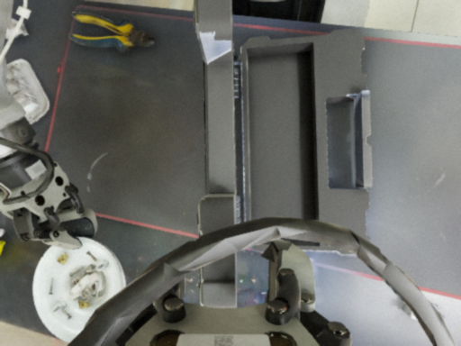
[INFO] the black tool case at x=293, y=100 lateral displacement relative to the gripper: 4.0 in right.
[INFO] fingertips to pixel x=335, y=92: 11.7 in.
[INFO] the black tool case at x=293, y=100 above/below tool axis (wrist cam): 6.6 in up.
